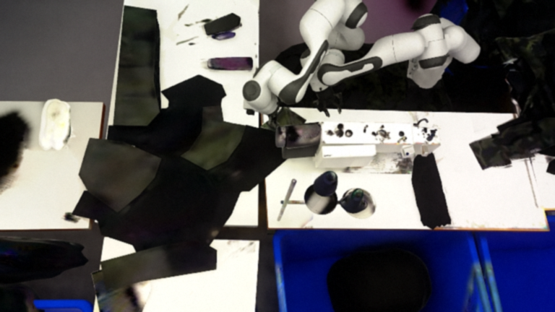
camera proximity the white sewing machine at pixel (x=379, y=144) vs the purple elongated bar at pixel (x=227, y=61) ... white sewing machine
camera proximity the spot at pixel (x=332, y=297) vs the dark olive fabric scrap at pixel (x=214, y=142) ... dark olive fabric scrap at pixel (x=214, y=142)
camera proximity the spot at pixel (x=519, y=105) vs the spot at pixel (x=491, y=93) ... spot at pixel (x=519, y=105)
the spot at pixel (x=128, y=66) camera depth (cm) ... 208
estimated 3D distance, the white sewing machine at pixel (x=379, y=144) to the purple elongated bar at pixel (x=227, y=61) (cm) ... 88
